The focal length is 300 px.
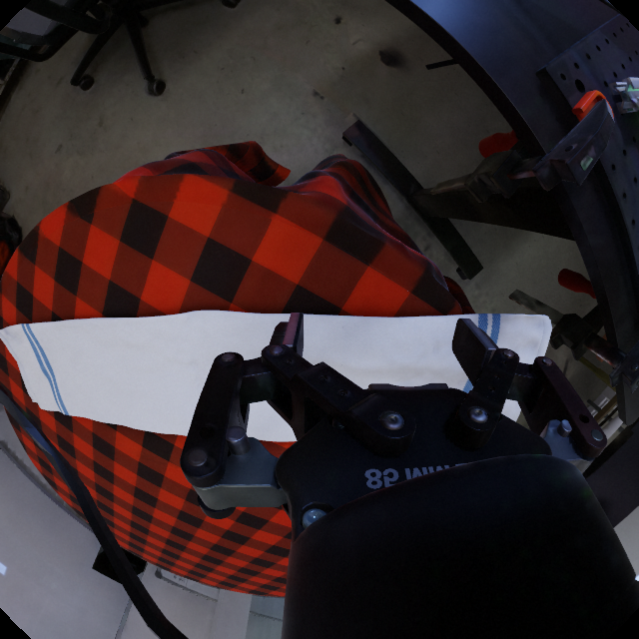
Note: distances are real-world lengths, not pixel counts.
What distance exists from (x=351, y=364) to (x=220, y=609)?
1547mm

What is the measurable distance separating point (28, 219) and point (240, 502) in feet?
5.558

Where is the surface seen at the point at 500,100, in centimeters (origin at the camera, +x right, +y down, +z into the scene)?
(12.0, -14.5, 13.2)

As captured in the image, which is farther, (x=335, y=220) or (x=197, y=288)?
(x=197, y=288)

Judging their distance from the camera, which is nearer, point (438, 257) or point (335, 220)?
point (335, 220)

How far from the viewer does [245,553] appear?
1.345ft

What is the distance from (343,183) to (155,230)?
17.6 cm

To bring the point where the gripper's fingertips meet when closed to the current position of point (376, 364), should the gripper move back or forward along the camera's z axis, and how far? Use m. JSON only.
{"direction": "forward", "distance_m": 0.068}

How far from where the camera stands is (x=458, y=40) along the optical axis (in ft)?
0.368

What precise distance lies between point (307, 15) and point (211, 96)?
0.451 meters

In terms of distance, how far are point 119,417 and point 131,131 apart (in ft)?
3.459

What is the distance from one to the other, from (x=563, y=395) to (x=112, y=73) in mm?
1485

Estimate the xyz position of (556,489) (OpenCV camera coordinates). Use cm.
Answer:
(3.7, 2.7, 3.0)

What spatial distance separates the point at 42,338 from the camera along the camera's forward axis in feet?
0.819

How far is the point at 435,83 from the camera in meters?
0.719

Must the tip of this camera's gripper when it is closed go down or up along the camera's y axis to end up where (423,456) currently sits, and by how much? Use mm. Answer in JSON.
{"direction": "down", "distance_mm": 36}

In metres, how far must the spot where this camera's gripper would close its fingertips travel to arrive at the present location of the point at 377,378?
0.098

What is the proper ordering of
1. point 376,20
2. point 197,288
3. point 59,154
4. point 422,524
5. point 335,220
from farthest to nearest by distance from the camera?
point 59,154, point 376,20, point 197,288, point 335,220, point 422,524

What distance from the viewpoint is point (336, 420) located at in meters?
0.084

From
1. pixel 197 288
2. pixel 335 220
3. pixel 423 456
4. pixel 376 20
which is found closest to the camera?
pixel 423 456

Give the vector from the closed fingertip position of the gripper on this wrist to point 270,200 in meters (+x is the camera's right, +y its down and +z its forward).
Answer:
(-0.072, -0.089, 0.035)

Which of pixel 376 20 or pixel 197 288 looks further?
pixel 376 20

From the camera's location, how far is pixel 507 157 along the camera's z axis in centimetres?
16.9

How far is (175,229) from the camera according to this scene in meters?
0.215

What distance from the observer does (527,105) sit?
0.408ft

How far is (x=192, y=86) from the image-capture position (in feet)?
2.407

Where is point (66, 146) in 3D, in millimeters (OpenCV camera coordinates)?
(-1075, -736, 775)
